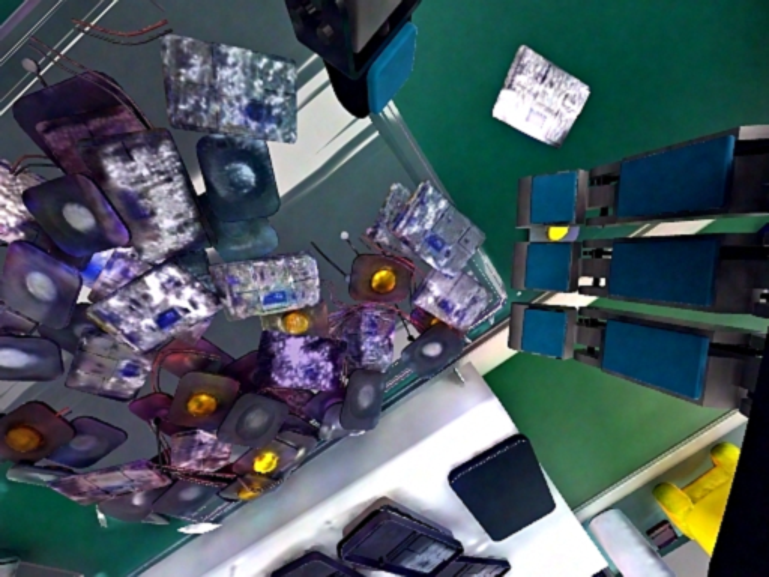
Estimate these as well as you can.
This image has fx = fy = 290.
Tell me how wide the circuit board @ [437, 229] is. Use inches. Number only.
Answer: 1.7
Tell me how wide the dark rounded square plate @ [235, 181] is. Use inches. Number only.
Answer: 1.5
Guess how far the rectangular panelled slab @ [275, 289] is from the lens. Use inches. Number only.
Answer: 7.8
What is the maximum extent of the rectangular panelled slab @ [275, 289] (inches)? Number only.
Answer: 2.6
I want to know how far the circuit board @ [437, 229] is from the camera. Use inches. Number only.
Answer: 8.0
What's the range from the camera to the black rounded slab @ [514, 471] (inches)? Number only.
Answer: 10.8
